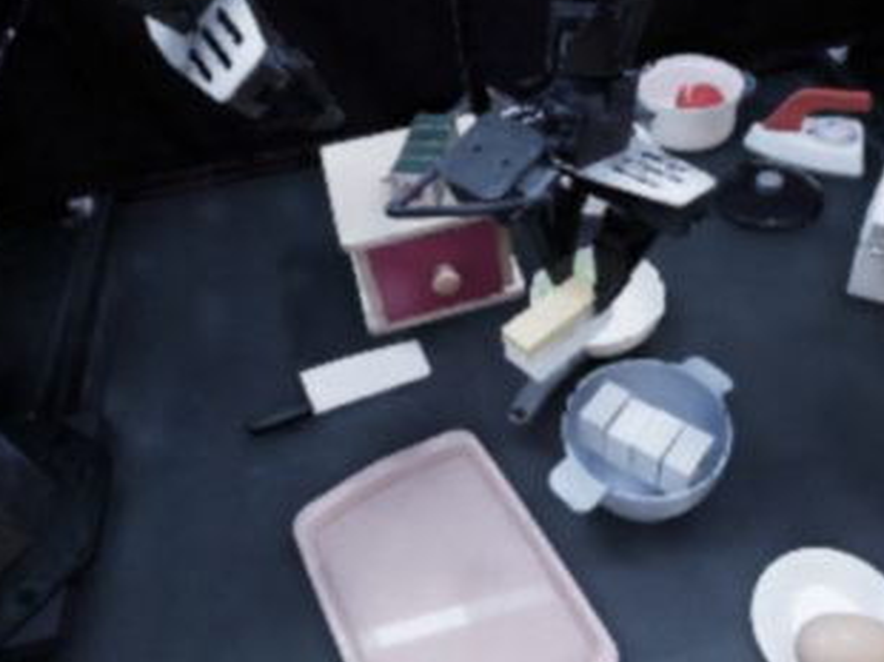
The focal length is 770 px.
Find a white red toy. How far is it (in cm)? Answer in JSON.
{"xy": [794, 129], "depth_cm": 82.6}
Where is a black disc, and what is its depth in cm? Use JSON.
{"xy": [757, 209], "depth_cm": 76.4}
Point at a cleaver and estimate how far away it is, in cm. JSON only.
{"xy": [337, 386], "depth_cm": 65.3}
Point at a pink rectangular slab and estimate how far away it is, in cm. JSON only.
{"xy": [463, 634], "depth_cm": 50.3}
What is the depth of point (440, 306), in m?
0.697
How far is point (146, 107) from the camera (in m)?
0.823
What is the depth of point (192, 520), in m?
0.580
